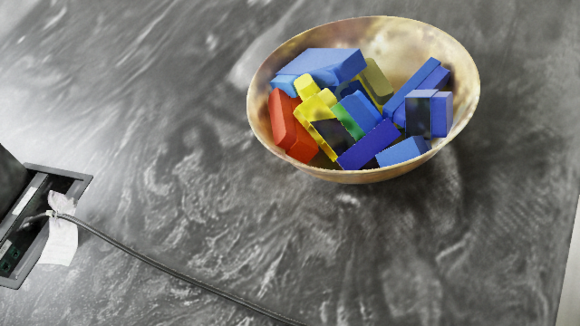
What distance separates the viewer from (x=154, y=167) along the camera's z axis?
135.6 cm

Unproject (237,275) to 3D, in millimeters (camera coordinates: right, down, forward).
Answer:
(-72, 156, 1187)

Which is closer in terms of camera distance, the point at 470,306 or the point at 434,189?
the point at 470,306

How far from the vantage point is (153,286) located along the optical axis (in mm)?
1194

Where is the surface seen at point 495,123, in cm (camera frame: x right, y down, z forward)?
(31.5, -6.1, 132.2)

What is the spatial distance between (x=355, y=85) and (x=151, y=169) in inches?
13.73

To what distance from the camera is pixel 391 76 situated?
140.8 cm

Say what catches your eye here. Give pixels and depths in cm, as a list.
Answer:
- blue brick (426,108): 122.0 cm
- red brick (288,136): 124.7 cm

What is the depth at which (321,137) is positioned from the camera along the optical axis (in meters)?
1.251

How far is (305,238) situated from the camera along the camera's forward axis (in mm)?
1216

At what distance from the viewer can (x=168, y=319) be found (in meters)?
1.153

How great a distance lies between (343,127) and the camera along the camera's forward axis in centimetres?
125.9

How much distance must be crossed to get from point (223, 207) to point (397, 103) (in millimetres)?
302

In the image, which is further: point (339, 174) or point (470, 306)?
point (339, 174)

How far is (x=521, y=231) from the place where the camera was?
1.175 metres

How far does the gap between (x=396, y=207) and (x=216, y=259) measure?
10.52 inches

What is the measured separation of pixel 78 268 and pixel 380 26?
60.7cm

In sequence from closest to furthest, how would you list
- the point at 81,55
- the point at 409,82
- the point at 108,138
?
the point at 409,82, the point at 108,138, the point at 81,55
